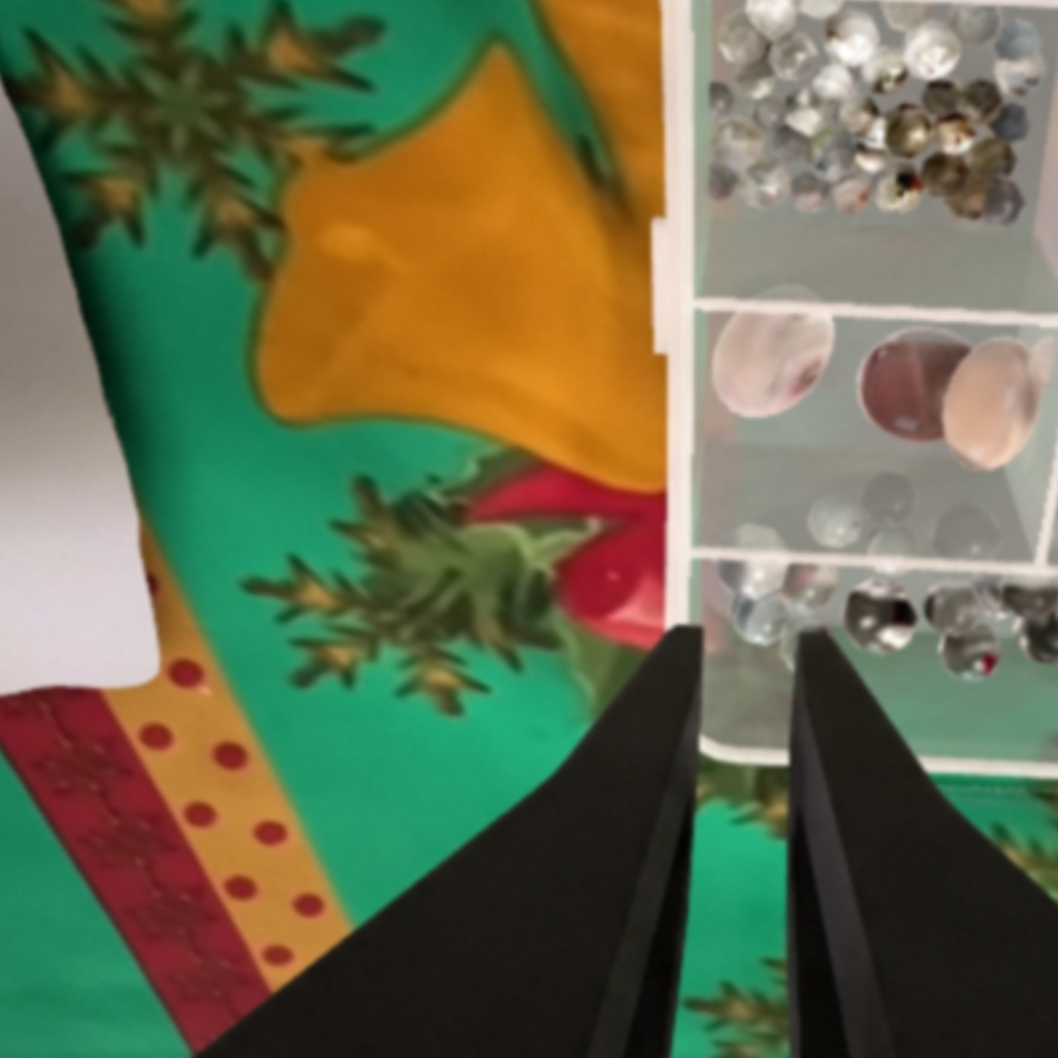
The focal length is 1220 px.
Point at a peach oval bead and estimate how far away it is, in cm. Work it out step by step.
Pixel: (987, 418)
Edges: (969, 467), (1015, 340)
Span in the image = sqrt((1015 - 969)^2 + (467 - 340)^2) = 135 px
Actual span: about 1.7 cm
Distance from the camera = focal length * actual span / span in the image = 1220 * 1.7 / 135 = 15.4 cm
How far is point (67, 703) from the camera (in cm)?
20.5
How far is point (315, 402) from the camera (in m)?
0.174
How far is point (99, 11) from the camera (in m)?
0.147
